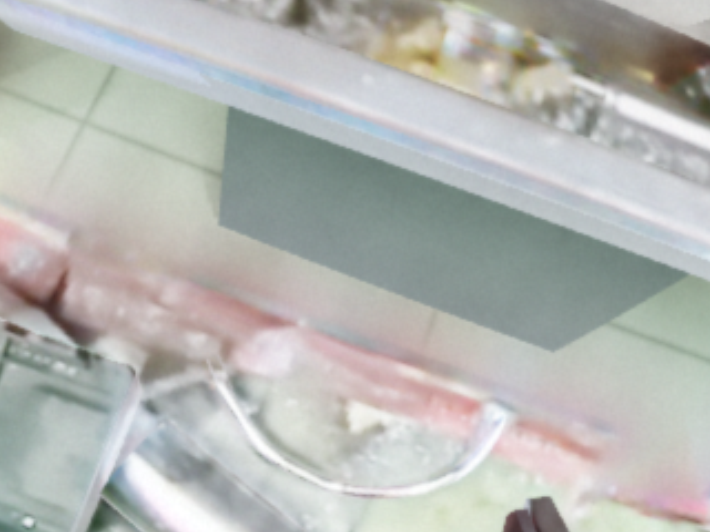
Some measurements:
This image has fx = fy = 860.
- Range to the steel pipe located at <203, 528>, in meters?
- 0.667 m
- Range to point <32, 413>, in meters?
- 0.650 m
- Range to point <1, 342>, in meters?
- 0.661 m
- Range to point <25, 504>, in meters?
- 0.627 m
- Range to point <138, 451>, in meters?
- 0.676 m
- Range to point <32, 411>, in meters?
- 0.650 m
